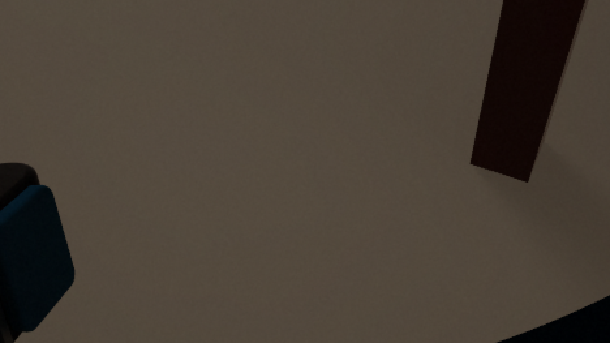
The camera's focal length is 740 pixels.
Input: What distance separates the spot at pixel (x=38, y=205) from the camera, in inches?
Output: About 5.1 inches
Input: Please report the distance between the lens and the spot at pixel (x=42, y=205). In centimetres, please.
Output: About 13.0 centimetres
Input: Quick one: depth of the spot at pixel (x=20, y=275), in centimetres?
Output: About 12.4 centimetres
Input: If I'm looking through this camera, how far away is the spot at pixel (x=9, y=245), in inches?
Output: About 4.8 inches
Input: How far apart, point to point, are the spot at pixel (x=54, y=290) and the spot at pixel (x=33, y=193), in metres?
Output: About 0.018 metres
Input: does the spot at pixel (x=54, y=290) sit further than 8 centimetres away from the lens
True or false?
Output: True
